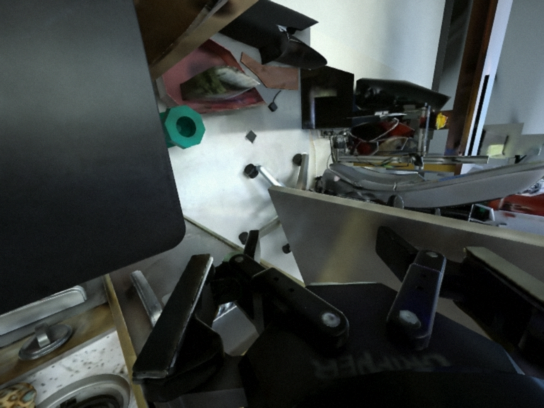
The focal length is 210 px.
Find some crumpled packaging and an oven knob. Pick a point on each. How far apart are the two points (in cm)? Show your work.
Crumpled packaging: pixel (210, 82), depth ≈ 72.3 cm
Oven knob: pixel (34, 345), depth ≈ 30.2 cm
Offset in the image plane ≈ 62.6 cm
Depth offset = 72.3 - 30.2 = 42.1 cm
Distance = √(offset in the image plane² + depth offset²) = √(62.6² + 42.1²) = 75.4 cm
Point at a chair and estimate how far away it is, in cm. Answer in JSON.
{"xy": [410, 193], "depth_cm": 89.7}
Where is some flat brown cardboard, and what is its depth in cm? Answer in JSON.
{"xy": [288, 82], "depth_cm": 120.7}
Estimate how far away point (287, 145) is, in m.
1.310
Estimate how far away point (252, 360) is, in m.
0.064
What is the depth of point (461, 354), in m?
0.063
